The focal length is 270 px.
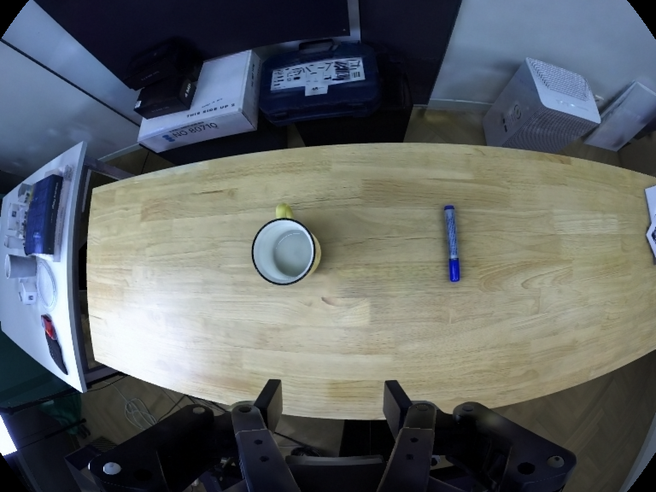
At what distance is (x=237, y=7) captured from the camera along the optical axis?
502 millimetres

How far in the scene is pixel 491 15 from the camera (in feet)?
1.70

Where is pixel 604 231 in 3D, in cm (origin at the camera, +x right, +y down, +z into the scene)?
(62.2, -3.4, 36.9)

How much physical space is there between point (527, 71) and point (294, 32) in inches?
31.83

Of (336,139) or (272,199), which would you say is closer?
(272,199)

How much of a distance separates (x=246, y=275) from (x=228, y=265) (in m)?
0.04

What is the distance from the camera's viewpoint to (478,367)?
0.40 m

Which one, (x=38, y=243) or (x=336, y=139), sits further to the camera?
(x=336, y=139)

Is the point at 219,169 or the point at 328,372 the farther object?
the point at 219,169

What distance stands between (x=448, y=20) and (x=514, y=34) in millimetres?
278

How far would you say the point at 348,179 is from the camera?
45.7cm

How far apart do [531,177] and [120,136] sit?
1883mm

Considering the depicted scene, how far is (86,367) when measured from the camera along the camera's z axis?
549 mm

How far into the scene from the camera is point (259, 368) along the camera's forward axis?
45.7cm

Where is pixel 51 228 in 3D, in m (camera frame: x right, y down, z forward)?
(-0.816, -0.052, 0.483)

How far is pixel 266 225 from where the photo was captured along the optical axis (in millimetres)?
381

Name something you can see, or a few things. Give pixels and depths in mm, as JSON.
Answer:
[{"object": "tool case", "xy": [307, 92], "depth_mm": 710}, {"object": "white carton", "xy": [214, 107], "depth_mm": 667}, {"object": "dark blue book", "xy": [49, 202], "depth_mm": 471}, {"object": "air purifier", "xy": [521, 110], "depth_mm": 720}, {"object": "yellow mug", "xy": [293, 251], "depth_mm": 450}]

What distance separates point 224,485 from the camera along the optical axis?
0.35 metres
